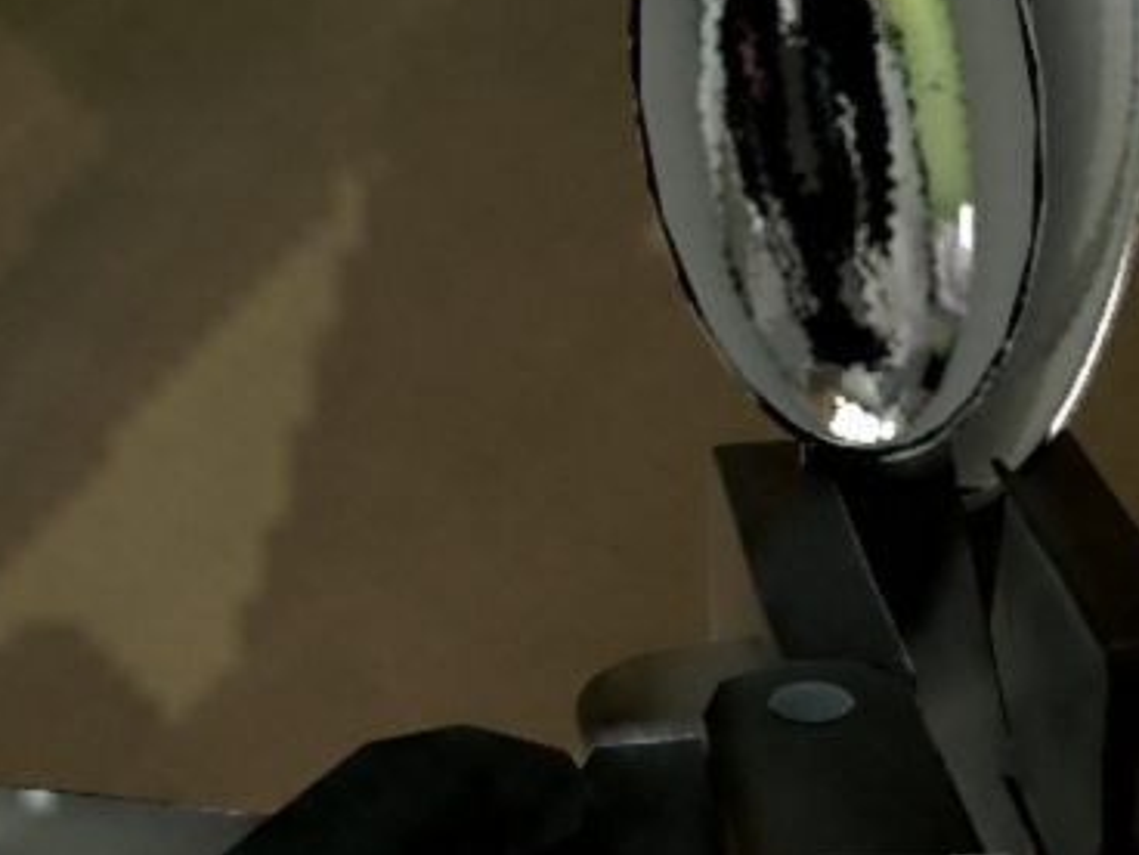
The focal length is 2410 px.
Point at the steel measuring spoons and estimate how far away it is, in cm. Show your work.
Location: (942, 88)
Endpoints: (681, 286), (1122, 294)
Apparent span = √((1122 - 681)² + (294 - 286)²) = 441 px
Physical span ≈ 2.8 cm
Depth = focal length × physical span / apparent span = 2410 × 2.8 / 441 = 15.3 cm
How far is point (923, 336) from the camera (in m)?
0.159
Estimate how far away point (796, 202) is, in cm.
15.9
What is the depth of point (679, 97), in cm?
15.3
